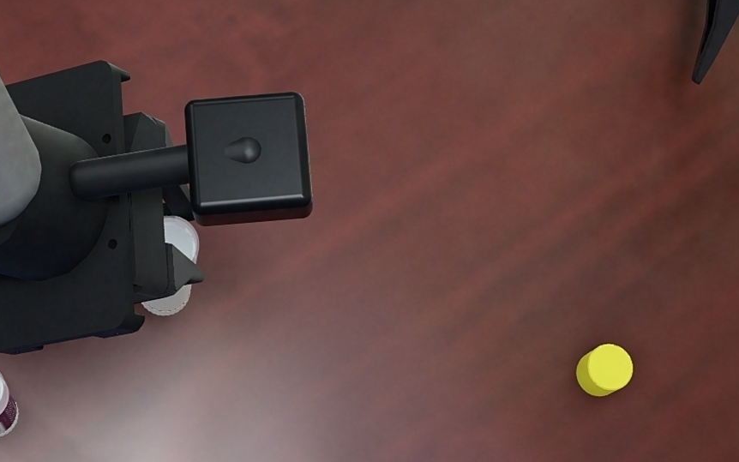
Operator: Give the depth of the yellow cylinder @ x=600, y=375 relative to the camera.
Robot: approximately 35.0 inches
Operator: How much distance separates the camera from the spot at pixel x=373, y=460?
Robot: approximately 34.8 inches
Operator: Does the spot at pixel x=266, y=166 or the spot at pixel x=577, y=53 sit farther from the camera?
Robot: the spot at pixel x=577, y=53
